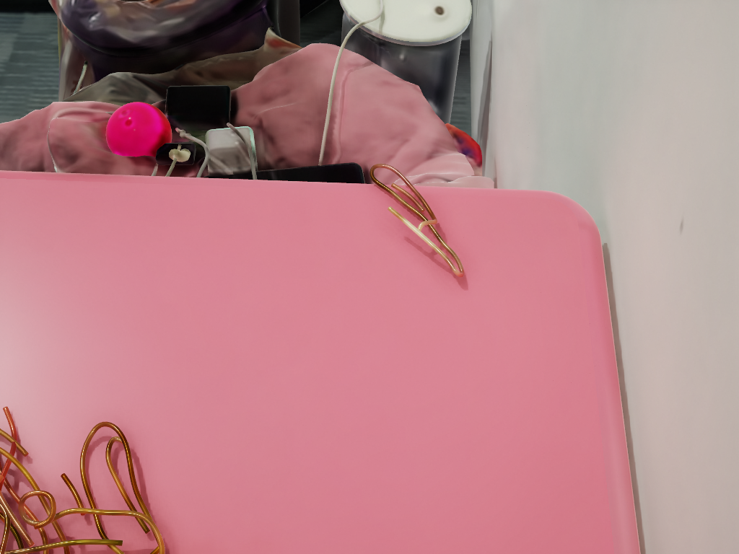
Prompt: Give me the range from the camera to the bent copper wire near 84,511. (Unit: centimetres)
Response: 34.0

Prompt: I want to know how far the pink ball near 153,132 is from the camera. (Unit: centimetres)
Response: 87.3

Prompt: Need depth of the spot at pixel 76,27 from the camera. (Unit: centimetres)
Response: 100.8

